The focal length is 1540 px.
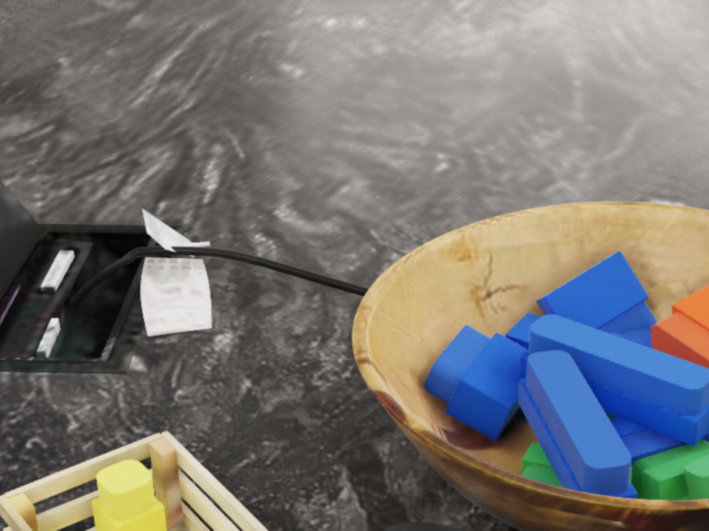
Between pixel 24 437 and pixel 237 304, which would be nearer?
pixel 24 437

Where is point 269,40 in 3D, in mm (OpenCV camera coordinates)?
(-92, -244, 1674)

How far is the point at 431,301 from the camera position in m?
1.054

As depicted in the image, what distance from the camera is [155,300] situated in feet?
3.868

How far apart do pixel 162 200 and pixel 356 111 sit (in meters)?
0.249

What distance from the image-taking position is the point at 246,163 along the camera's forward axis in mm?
1401

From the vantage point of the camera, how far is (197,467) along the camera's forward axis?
901 mm

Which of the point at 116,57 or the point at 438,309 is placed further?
the point at 116,57

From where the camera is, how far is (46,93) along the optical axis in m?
1.561

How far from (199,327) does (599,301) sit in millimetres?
298

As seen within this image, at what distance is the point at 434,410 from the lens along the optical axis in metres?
1.010

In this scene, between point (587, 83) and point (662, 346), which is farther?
point (587, 83)

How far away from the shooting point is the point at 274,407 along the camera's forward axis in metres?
1.058

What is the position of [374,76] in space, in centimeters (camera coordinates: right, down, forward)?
(2.0, -19.3, 157.5)

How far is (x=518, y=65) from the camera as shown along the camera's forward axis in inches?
62.48

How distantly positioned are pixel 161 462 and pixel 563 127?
66.3cm

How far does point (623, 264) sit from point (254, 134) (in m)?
0.495
